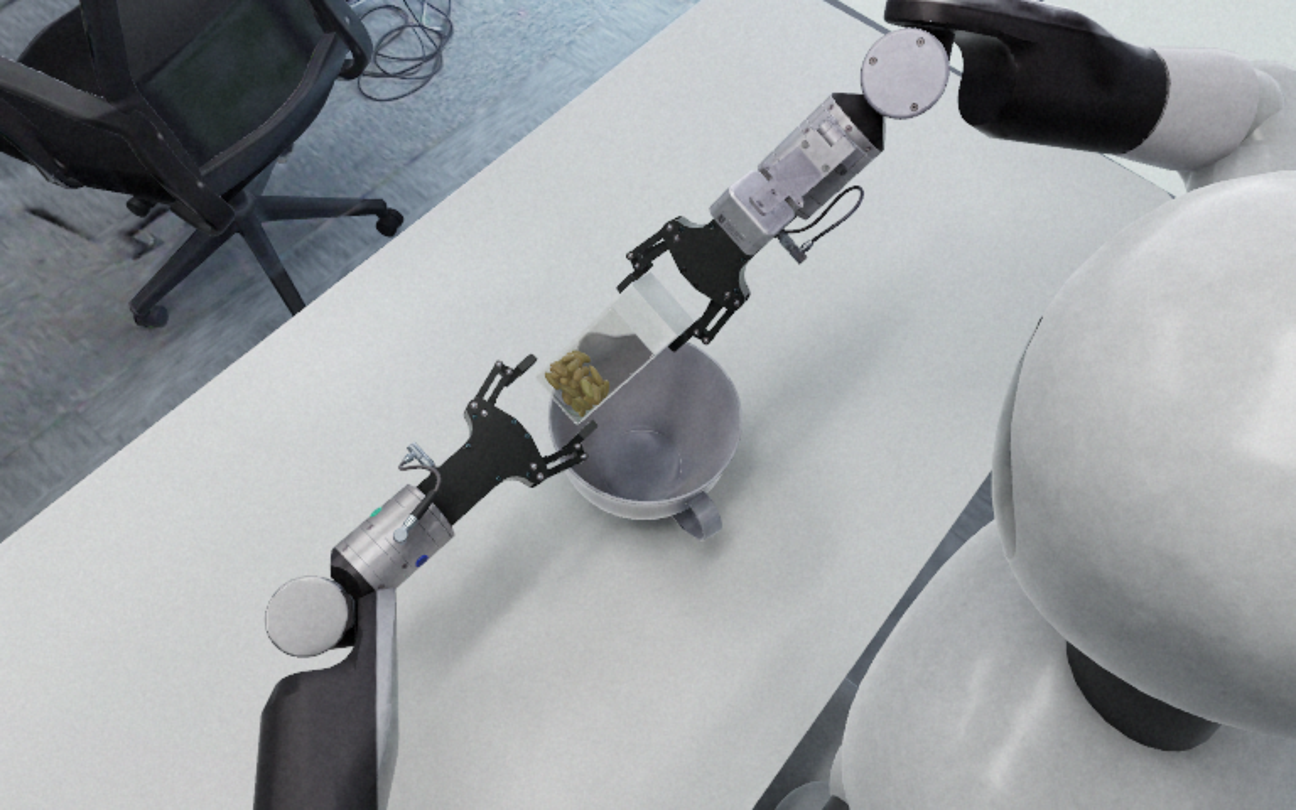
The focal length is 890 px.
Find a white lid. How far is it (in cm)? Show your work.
Position in the image: (664, 311)
Edge pixels: (627, 285), (675, 339)
Apparent size = sqrt((675 - 627)**2 + (339 - 285)**2) = 72 px
Real size ~ 5.7 cm
Depth = focal length * real size / apparent size = 890 * 5.7 / 72 = 70.5 cm
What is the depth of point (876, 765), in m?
0.48
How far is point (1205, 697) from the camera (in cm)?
29.1
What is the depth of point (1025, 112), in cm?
62.9
